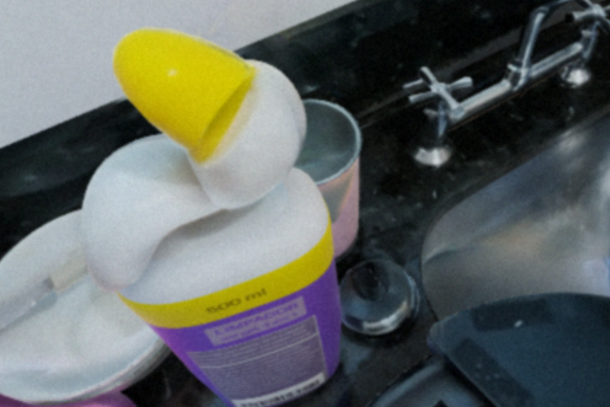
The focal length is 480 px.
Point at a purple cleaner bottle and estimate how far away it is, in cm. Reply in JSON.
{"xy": [206, 221], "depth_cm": 19.1}
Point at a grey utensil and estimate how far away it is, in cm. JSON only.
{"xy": [3, 317], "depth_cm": 29.0}
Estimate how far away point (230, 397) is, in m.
0.291
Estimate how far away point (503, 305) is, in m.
0.286
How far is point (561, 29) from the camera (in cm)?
58.5
